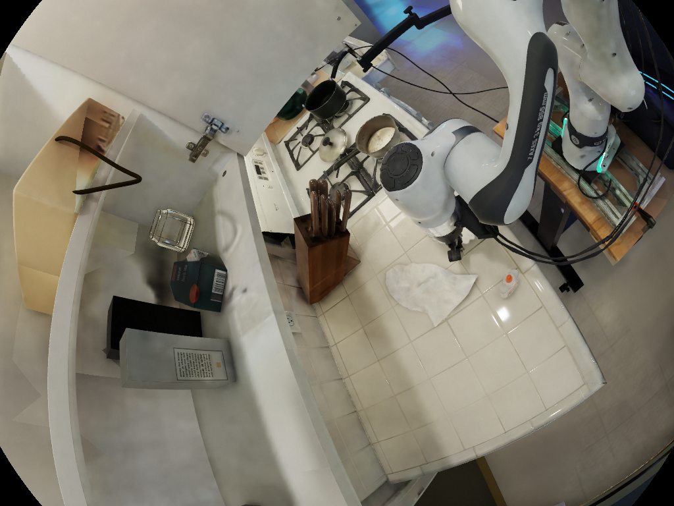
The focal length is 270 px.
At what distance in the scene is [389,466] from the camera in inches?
22.71

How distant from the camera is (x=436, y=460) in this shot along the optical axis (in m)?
0.51

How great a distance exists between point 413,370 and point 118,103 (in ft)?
2.86

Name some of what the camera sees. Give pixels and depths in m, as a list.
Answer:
- black pot [324, 105]: 0.996 m
- dark teal carton [203, 284]: 0.351 m
- white crumpled paper sheet [447, 288]: 0.628 m
- light tan container [67, 153]: 0.179 m
- grate [370, 195]: 0.867 m
- grey carton [153, 371]: 0.232 m

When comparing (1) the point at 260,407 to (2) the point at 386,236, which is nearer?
(1) the point at 260,407

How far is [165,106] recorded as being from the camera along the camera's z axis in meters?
0.35

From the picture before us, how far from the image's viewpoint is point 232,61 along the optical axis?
359mm

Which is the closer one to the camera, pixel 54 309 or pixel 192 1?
pixel 54 309

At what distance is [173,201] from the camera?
0.52 meters

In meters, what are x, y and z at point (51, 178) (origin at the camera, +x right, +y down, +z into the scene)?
(-0.290, -0.075, 0.152)

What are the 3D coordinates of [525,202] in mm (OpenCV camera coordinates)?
(238, -63, 276)

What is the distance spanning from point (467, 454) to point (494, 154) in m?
0.66

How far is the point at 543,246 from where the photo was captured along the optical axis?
1.11m

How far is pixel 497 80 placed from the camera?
1.54m

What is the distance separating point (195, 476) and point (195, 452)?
0.04 m

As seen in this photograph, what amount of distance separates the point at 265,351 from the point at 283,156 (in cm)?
115.8

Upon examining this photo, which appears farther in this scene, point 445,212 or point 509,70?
point 445,212

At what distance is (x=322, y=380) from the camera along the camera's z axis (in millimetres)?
684
